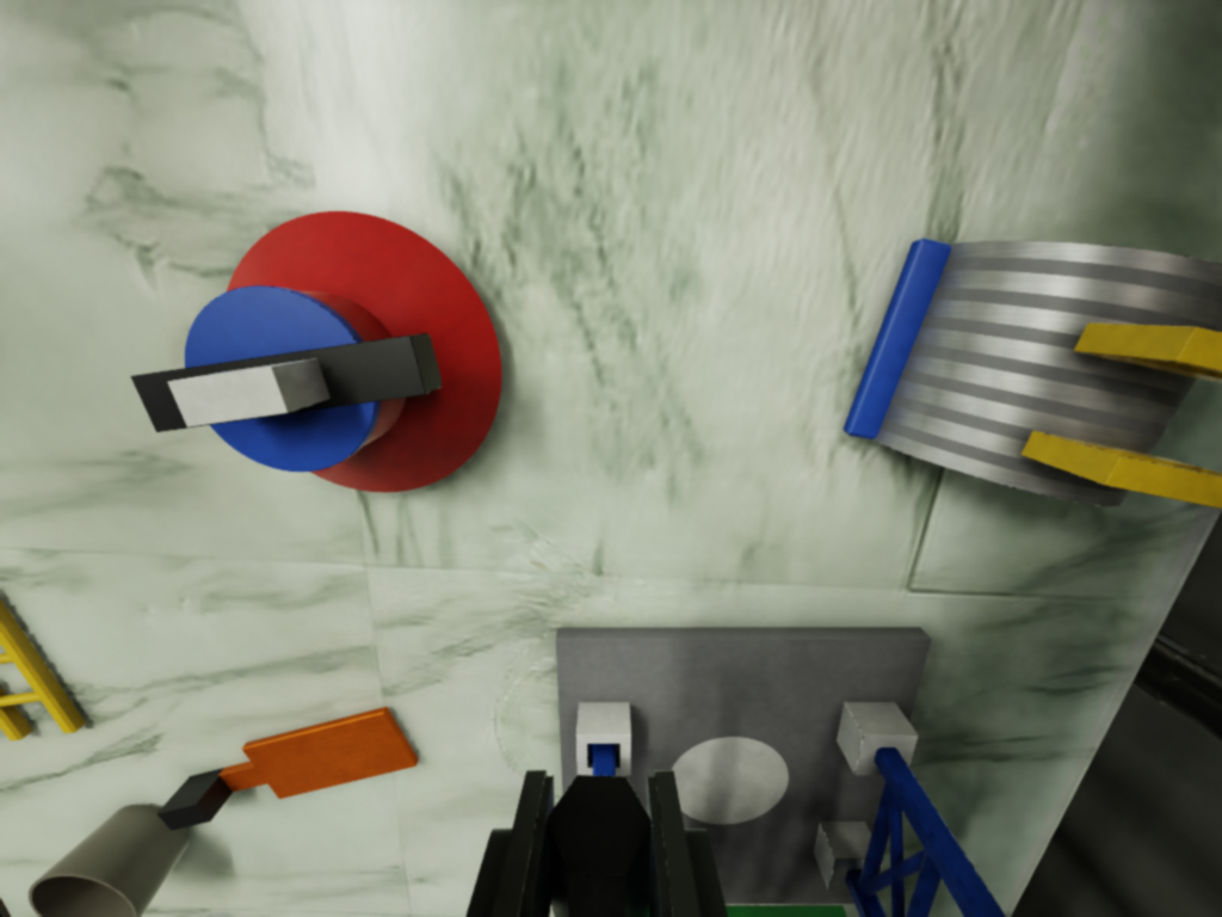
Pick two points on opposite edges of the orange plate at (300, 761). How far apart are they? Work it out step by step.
Actual size ≈ 15.5 cm
Opposite edges: (171, 796), (404, 734)
Apparent size = sqrt((404 - 171)^2 + (796 - 734)^2) = 241 px
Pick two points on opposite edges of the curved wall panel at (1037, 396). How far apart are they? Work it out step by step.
Actual size ≈ 9.4 cm
Opposite edges: (1030, 491), (1049, 241)
Apparent size = sqrt((1049 - 1030)^2 + (491 - 241)^2) = 251 px
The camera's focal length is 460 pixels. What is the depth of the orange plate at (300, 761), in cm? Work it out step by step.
Depth = focal length * actual size / apparent size = 460 * 15.5 / 241 = 29.6 cm
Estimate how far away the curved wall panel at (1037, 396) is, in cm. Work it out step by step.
Depth = focal length * actual size / apparent size = 460 * 9.4 / 251 = 17.2 cm
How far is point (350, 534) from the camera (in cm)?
24.9
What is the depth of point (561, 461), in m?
0.236
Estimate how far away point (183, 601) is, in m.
0.262
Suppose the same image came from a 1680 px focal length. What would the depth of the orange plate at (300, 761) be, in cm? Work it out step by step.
Depth = focal length * actual size / apparent size = 1680 * 15.5 / 241 = 108.0 cm
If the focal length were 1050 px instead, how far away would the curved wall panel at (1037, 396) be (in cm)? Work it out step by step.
Depth = focal length * actual size / apparent size = 1050 * 9.4 / 251 = 39.3 cm
